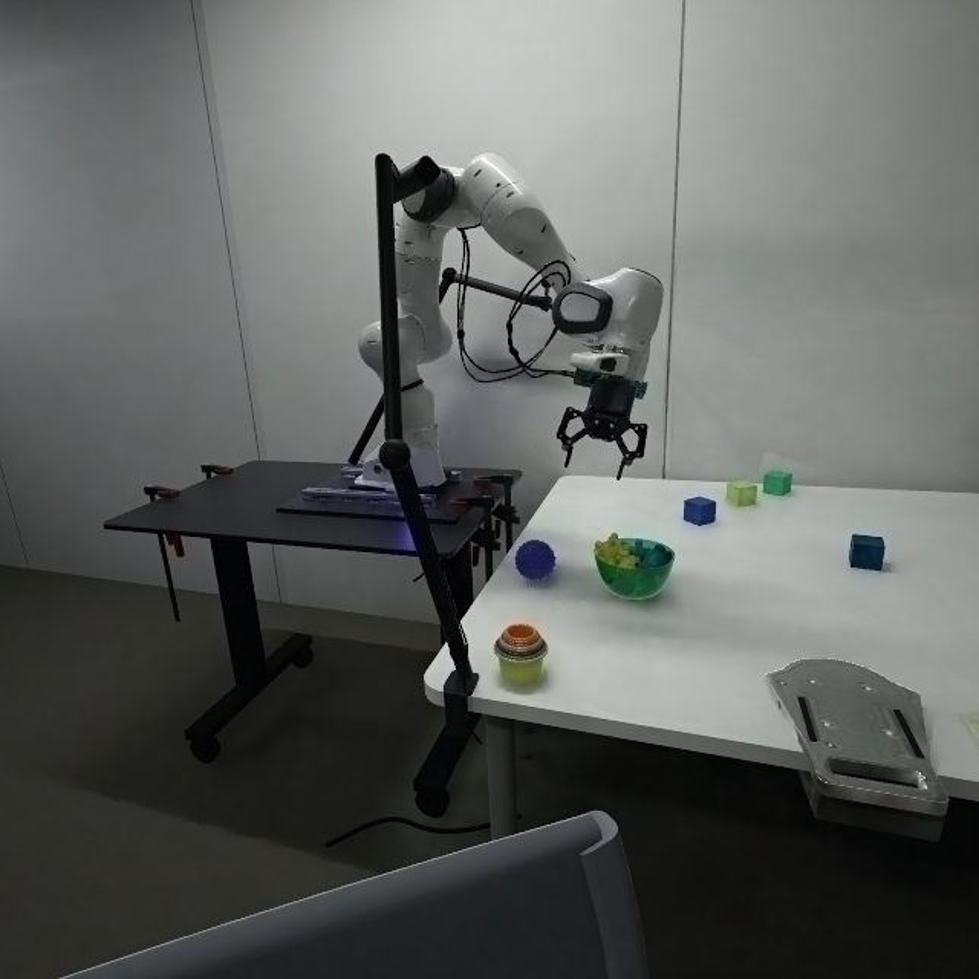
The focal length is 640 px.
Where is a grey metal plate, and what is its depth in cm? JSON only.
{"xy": [855, 765], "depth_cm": 76.5}
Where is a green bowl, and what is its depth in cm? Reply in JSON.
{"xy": [647, 583], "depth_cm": 117.5}
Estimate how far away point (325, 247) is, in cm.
212.7
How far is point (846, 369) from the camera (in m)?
1.71
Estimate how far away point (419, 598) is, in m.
2.41
